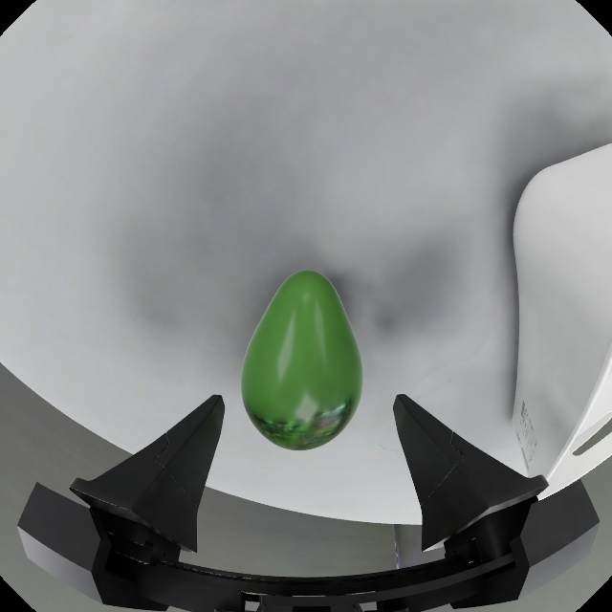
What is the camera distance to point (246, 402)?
0.118 m

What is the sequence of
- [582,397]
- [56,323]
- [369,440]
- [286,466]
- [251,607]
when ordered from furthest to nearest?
[251,607] → [286,466] → [369,440] → [56,323] → [582,397]

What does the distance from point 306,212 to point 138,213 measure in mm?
85

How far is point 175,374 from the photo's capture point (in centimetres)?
17.6

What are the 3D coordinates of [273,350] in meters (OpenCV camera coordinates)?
(-0.013, 0.017, 0.106)

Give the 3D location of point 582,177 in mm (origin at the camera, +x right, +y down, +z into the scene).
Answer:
(119, -55, 69)

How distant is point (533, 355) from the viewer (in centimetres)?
12.9

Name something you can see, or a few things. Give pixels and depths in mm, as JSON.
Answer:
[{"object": "green avocado", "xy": [321, 358], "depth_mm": 104}]

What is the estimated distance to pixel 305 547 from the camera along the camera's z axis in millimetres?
867

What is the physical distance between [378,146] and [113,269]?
0.501ft

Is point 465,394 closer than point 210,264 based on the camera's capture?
No

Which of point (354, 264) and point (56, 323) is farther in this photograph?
point (56, 323)

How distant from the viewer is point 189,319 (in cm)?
15.2

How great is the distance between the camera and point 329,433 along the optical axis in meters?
0.114

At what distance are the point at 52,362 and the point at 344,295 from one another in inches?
10.36

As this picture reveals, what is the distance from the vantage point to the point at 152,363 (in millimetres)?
172

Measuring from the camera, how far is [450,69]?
8.2cm

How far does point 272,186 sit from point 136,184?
0.225 feet
